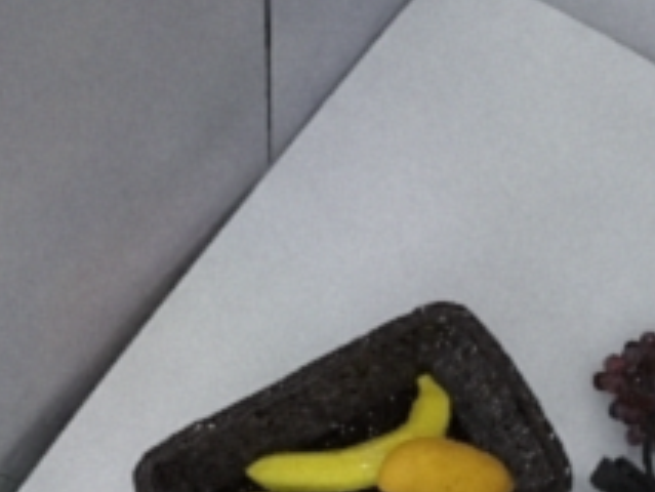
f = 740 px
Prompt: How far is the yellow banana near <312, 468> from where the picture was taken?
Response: 56.1 cm

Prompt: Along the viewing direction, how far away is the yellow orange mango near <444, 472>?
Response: 53.2 cm

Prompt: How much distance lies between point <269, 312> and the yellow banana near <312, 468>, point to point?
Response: 16.1 cm

